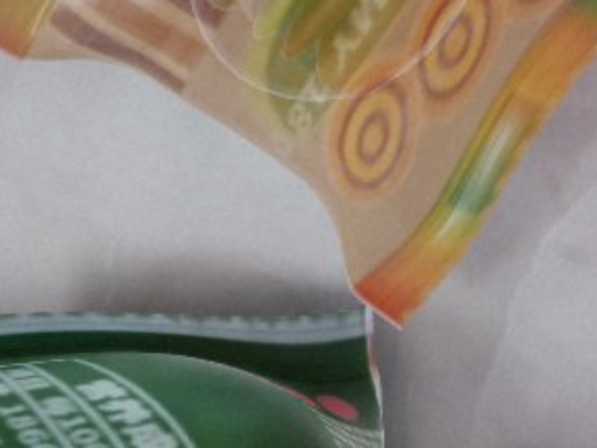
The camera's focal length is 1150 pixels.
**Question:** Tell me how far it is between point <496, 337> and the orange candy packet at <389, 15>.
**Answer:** 4.2 cm.

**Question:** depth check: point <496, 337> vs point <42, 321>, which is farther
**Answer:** Point <496, 337>.

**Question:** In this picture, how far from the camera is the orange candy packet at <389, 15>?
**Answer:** 9.9 cm.

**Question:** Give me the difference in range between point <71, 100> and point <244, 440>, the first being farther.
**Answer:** 2.7 cm.

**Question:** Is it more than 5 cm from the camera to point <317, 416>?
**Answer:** Yes.

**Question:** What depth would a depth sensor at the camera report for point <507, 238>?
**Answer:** 12.5 cm.

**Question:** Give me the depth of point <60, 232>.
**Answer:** 12.0 cm.

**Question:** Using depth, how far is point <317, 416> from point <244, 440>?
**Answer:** 1.1 cm.

